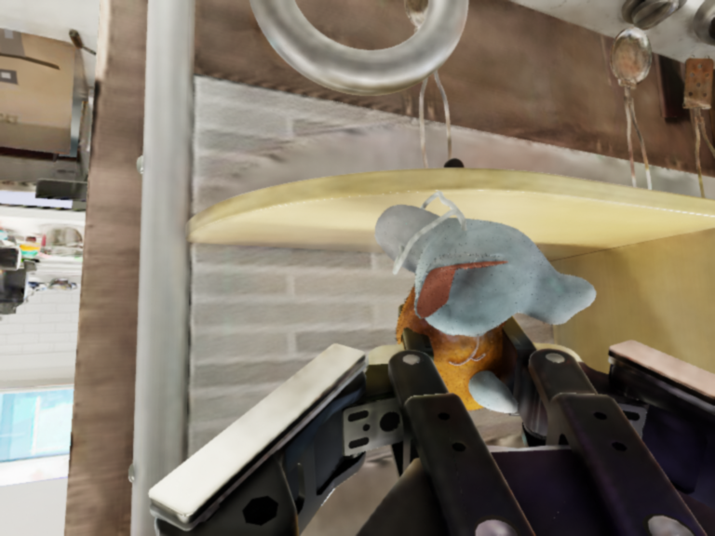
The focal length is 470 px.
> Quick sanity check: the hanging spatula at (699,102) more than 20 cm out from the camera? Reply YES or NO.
YES.
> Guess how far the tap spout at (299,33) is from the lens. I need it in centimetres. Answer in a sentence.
Measured from the camera, the tap spout at (299,33) is 18.9 cm away.
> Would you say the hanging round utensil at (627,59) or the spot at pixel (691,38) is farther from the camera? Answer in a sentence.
Between the hanging round utensil at (627,59) and the spot at pixel (691,38), the greater distance from the camera belongs to the spot at pixel (691,38).
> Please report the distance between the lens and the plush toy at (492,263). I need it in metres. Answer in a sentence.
In this image, the depth of the plush toy at (492,263) is roughly 0.103 m.
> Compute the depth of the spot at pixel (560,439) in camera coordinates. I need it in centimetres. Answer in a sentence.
The camera sees the spot at pixel (560,439) at a depth of 9.9 cm.
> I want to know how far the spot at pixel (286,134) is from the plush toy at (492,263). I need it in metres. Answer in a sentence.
Taking depth into account, the spot at pixel (286,134) and the plush toy at (492,263) are 0.215 m apart.
